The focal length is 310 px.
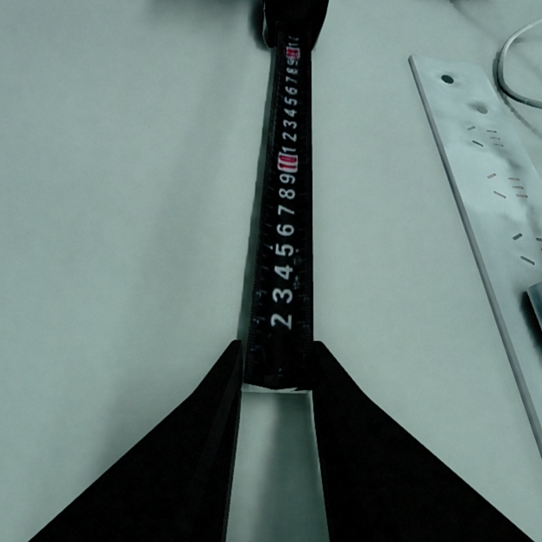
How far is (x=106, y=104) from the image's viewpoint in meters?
0.172

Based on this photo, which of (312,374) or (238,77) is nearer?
(312,374)

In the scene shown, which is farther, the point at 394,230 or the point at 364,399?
the point at 394,230

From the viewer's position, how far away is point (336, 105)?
0.651ft

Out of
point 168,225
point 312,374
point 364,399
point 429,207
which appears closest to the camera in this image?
point 364,399

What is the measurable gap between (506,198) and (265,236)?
0.149 meters

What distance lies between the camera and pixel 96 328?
0.123 m

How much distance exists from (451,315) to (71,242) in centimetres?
17.5

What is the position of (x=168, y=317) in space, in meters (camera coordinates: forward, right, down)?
(0.128, -0.042, 0.018)

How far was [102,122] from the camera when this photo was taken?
0.166 metres

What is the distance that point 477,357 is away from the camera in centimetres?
13.9

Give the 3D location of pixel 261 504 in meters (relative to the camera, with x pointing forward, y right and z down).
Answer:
(0.108, -0.003, 0.076)

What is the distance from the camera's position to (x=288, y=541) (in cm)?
10.5

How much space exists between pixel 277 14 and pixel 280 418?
234 millimetres

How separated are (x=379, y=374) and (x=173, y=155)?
0.146 metres

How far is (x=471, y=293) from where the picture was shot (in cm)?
15.2

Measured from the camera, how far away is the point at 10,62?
17.6cm

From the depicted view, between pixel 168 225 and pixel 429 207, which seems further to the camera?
pixel 429 207

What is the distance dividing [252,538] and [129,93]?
0.721ft

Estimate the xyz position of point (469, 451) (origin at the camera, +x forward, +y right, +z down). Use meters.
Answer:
(0.124, 0.074, 0.067)

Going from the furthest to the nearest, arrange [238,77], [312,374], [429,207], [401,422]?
[238,77], [429,207], [401,422], [312,374]

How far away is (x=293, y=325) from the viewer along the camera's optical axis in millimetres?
112

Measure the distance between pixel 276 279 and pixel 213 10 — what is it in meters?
0.239
